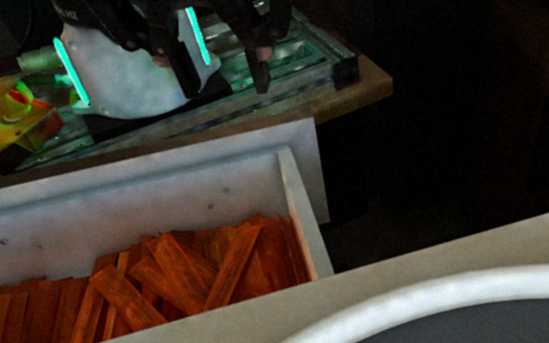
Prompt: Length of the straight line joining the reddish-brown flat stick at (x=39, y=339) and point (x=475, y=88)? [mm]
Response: I'd say 986 millimetres.

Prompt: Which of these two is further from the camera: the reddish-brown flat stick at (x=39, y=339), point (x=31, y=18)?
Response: point (x=31, y=18)

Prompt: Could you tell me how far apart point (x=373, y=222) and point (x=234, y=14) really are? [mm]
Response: Best guess: 1232 millimetres.

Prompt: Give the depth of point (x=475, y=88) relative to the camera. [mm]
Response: Around 1159 millimetres.

